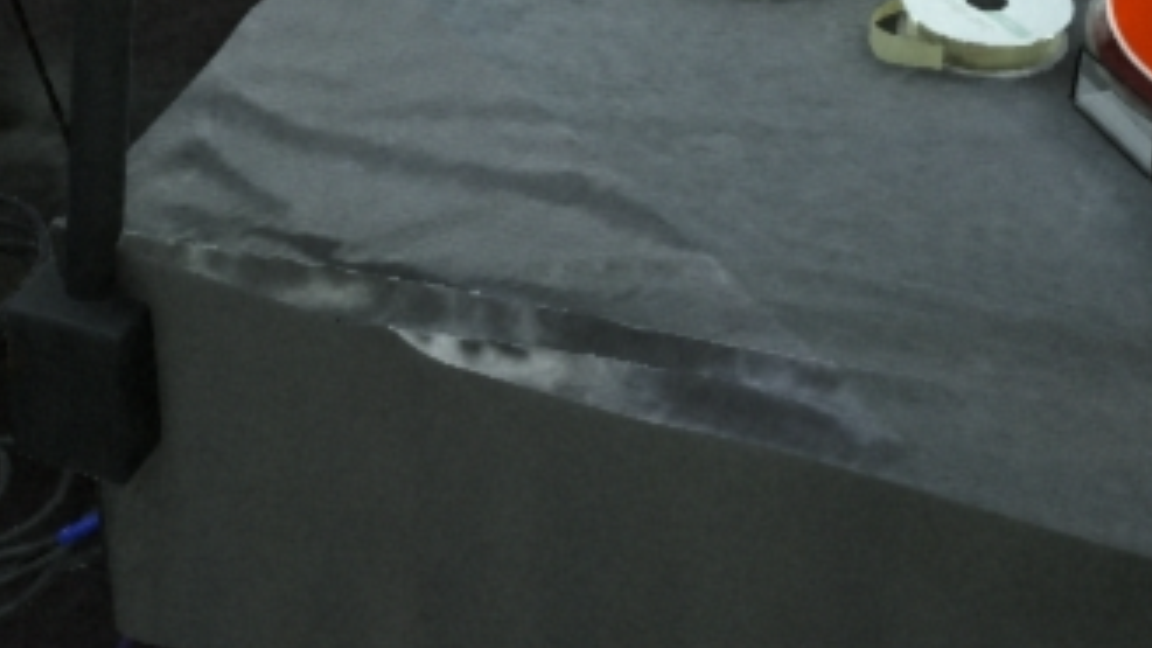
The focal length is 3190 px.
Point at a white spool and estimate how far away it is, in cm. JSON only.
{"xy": [971, 40], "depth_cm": 153.1}
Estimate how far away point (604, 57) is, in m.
1.559
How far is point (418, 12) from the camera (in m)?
1.598
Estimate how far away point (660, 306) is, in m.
1.382
